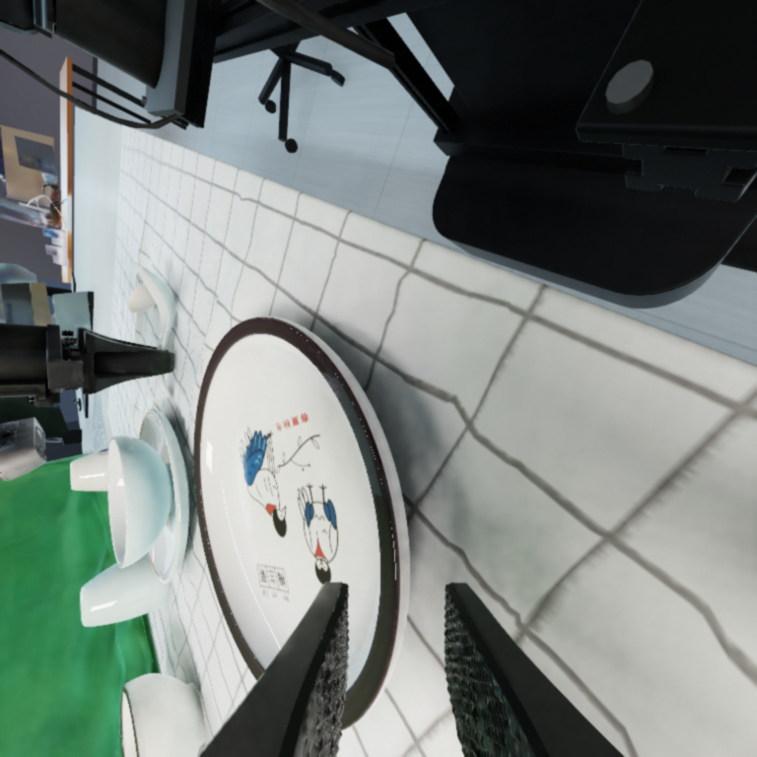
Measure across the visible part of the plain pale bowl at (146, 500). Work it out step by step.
Physical size ≈ 10.8 cm
Edge pixels: (138, 438), (144, 554)
Size in the image = √((144 - 138)² + (554 - 438)²) = 116 px
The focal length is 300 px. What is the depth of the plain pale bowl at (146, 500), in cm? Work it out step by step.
Depth = focal length · physical size / size in the image = 300 · 10.8 / 116 = 27.9 cm
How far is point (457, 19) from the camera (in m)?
0.391
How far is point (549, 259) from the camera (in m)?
0.566
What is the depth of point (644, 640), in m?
0.069
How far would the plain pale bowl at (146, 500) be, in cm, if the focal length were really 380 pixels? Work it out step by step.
Depth = focal length · physical size / size in the image = 380 · 10.8 / 116 = 35.4 cm
